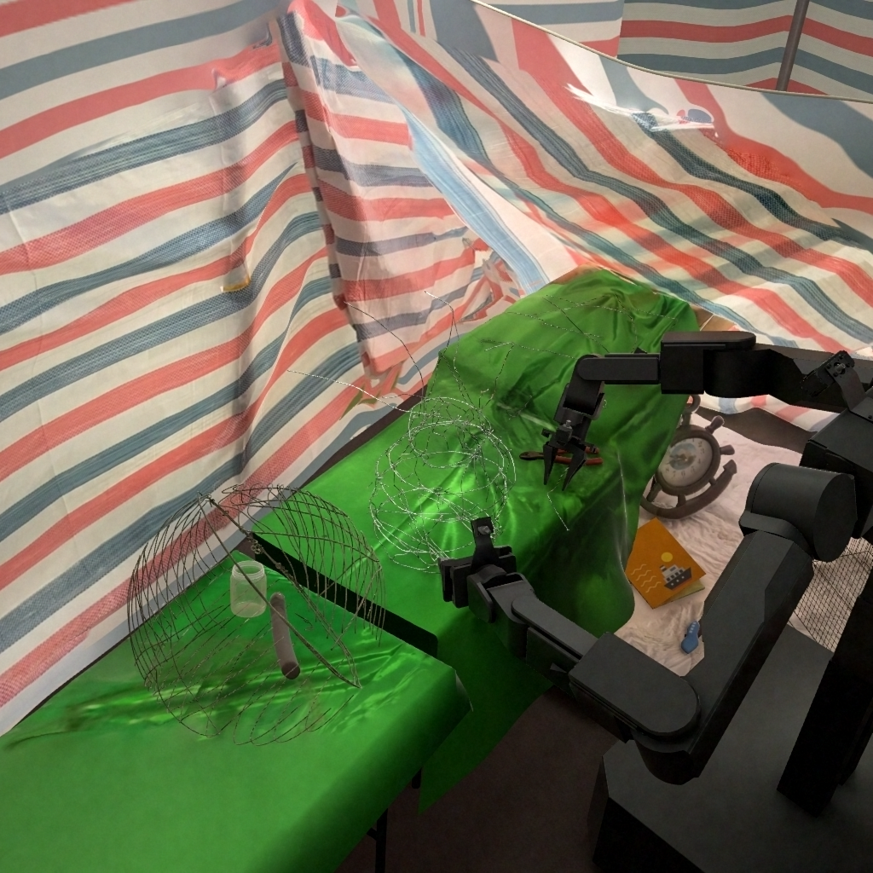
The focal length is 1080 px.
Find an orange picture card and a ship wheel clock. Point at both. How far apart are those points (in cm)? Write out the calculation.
Orange picture card: pixel (655, 550), depth ≈ 262.5 cm
Ship wheel clock: pixel (685, 461), depth ≈ 274.5 cm
Difference in the image plane ≈ 23.6 cm
Depth difference = 274.5 - 262.5 = 12.0 cm
Total distance = √(difference in the image plane² + depth difference²) = √(23.6² + 12.0²) = 26.5 cm
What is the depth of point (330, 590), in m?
1.857
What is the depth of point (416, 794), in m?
2.164
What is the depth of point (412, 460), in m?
2.108
